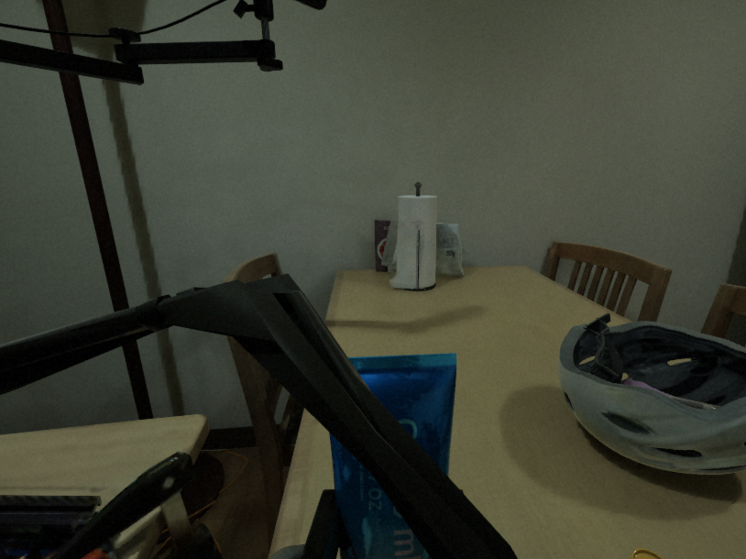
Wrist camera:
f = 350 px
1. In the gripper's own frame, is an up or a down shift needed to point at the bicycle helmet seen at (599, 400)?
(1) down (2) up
1
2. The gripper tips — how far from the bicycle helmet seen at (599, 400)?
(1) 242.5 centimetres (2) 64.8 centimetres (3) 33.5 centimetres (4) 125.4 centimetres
3
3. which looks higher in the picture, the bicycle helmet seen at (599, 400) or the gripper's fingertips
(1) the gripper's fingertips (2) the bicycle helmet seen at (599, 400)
2
